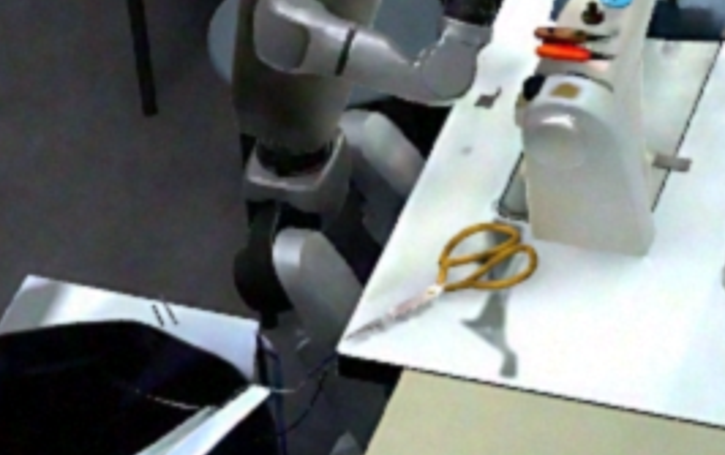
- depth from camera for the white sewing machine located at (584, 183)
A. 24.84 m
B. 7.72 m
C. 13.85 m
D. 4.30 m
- D
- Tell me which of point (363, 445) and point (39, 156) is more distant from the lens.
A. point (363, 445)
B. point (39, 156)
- B
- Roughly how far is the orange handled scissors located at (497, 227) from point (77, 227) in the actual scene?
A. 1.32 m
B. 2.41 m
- A
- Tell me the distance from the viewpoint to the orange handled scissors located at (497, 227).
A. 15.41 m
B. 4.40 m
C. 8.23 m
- B
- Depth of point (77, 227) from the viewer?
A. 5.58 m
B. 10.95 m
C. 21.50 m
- A
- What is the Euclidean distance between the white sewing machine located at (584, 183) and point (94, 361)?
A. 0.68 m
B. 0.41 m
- A
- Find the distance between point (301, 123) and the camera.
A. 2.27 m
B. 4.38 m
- B
